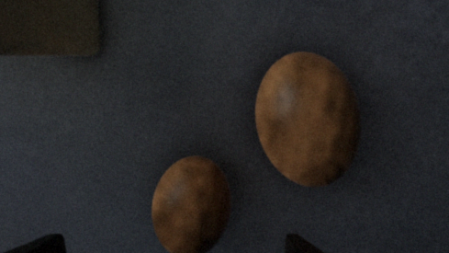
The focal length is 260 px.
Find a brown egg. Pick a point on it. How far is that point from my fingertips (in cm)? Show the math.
Where the fingertips would meet: pixel (175, 246), depth ≈ 10.1 cm
Brown egg: pixel (299, 125), depth ≈ 9.6 cm
Ahead = object depth − fingertip depth = 9.6 − 10.1 = -0.5 cm
Right of the fingertips ≈ 4.7 cm
Down from the fingertips ≈ -4.6 cm
Straight-line distance = √(ahead² + right² + down²) = √((-0.5)² + 4.7² + (-4.6)²) = 6.6 cm
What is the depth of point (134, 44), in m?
0.143
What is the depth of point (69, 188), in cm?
19.0
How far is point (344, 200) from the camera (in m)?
0.148
